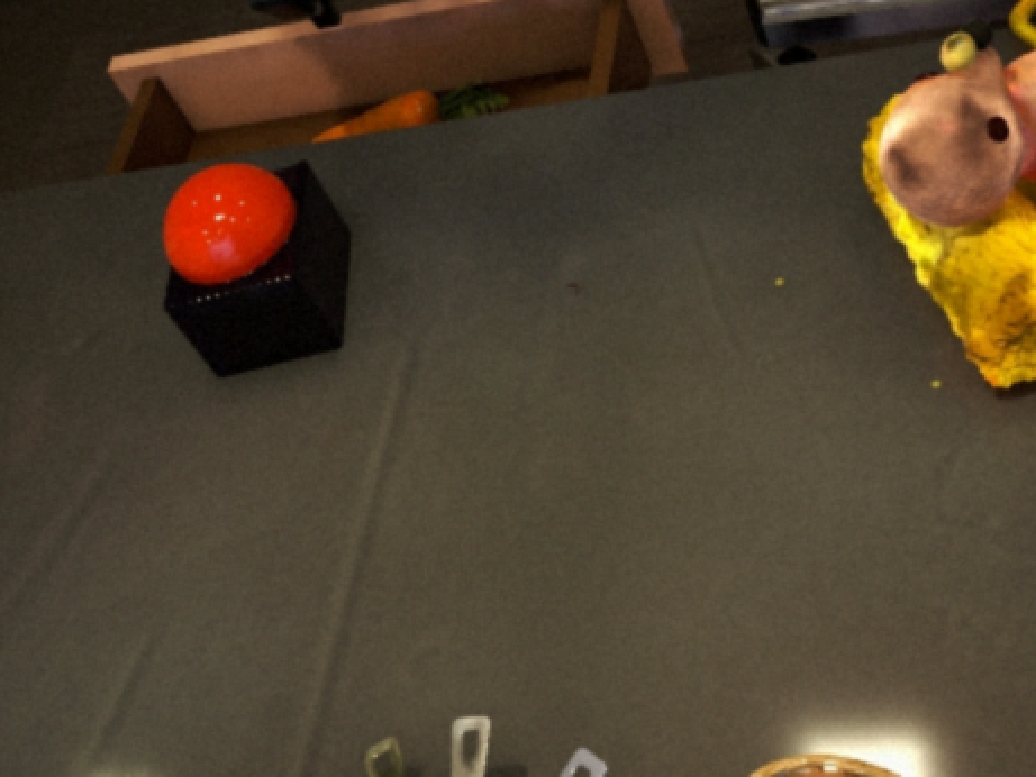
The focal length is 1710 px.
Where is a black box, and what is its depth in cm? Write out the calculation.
Pixel: (270, 279)
Edge pixels: (257, 168), (257, 368)
Apparent span = 368 - 168 = 200 px
True span: about 13.2 cm
Distance from the camera = focal length * true span / apparent span = 1710 * 13.2 / 200 = 112.9 cm
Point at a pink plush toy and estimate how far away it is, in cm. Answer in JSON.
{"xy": [978, 138], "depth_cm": 87.1}
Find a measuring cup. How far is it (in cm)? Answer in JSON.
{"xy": [473, 762], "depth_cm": 82.7}
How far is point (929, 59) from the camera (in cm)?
109.5
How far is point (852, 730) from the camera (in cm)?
83.0
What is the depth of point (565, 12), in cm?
136.4
